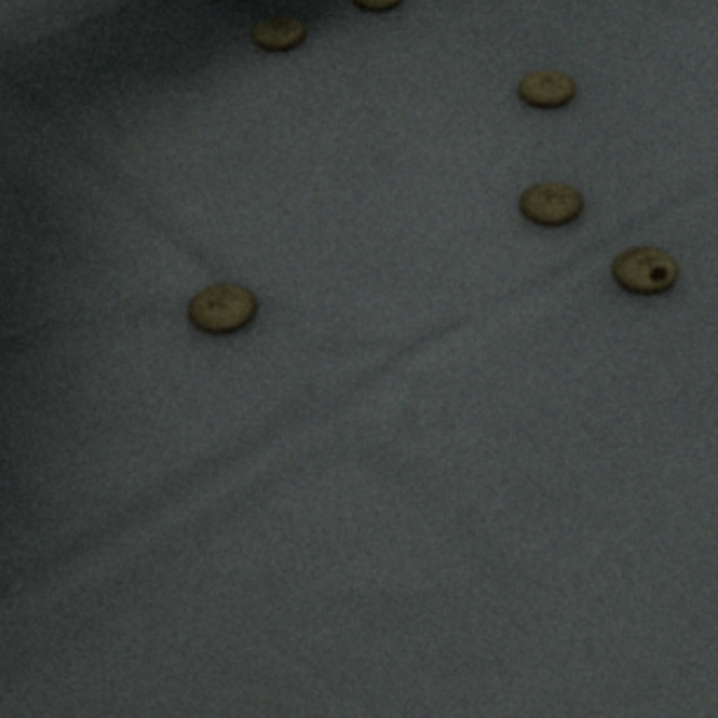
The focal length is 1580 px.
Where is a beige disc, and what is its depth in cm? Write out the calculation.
Position in the image: (646, 271)
Edges: (612, 271), (680, 271)
Size in the image = 680 - 612 = 68 px
Actual size ~ 2.5 cm
Distance from the camera = focal length * actual size / size in the image = 1580 * 2.5 / 68 = 58.1 cm
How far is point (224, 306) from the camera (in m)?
0.568
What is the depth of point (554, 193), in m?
0.613
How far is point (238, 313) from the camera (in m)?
0.566
